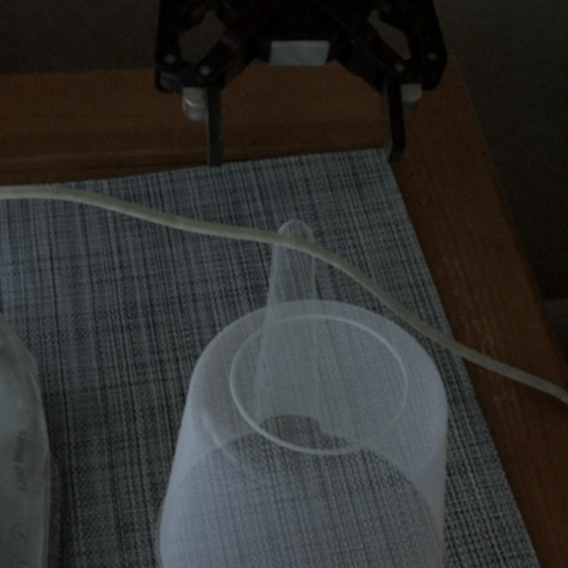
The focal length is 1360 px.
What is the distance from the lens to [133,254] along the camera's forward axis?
75.0 cm

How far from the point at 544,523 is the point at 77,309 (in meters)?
0.264

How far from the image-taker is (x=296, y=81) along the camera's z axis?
33.83 inches

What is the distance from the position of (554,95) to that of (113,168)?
62.3cm

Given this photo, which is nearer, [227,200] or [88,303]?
[88,303]

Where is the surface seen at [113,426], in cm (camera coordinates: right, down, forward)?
(-8.4, 7.0, 67.1)

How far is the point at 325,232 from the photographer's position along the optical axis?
76.9 centimetres

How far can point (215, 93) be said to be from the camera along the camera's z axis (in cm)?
68.2

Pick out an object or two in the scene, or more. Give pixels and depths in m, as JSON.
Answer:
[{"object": "white translucent jug", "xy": [344, 555], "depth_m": 0.541}, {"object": "white iron power cord", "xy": [522, 376], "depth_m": 0.664}]

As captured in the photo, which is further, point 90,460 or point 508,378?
point 508,378

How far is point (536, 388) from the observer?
27.69 inches

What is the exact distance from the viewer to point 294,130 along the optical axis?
828mm

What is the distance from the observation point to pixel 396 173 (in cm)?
80.7

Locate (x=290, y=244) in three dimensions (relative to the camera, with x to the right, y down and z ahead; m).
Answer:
(0.003, -0.017, 0.580)

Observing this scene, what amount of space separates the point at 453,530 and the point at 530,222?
0.824m

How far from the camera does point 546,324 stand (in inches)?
28.92

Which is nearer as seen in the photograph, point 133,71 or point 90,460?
point 90,460

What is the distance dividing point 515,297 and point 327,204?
12.1cm
